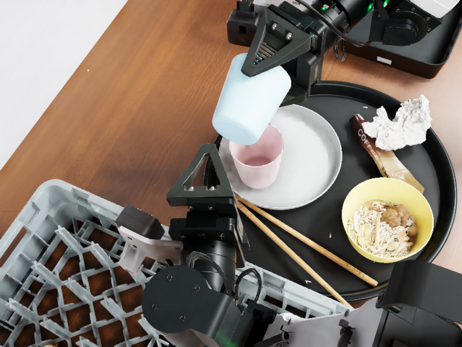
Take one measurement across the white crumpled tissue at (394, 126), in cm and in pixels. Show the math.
True size ≈ 9.6 cm
Edges: (367, 134), (430, 116)
Apparent size = √((430 - 367)² + (134 - 116)²) = 66 px
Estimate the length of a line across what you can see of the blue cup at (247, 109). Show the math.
True size ≈ 8.6 cm
Edges: (235, 142), (261, 73)
Apparent size = √((261 - 235)² + (142 - 73)²) = 74 px
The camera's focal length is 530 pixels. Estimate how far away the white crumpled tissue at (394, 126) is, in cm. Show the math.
Depth = focal length × true size / apparent size = 530 × 9.6 / 66 = 77.1 cm
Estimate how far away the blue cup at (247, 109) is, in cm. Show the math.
Depth = focal length × true size / apparent size = 530 × 8.6 / 74 = 61.6 cm
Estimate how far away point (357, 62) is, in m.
0.908
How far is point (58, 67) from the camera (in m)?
0.904
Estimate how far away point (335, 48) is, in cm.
63.9
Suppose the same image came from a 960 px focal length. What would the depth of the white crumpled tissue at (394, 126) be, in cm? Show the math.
Depth = focal length × true size / apparent size = 960 × 9.6 / 66 = 139.6 cm
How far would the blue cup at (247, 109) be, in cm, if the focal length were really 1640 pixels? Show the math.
Depth = focal length × true size / apparent size = 1640 × 8.6 / 74 = 190.6 cm
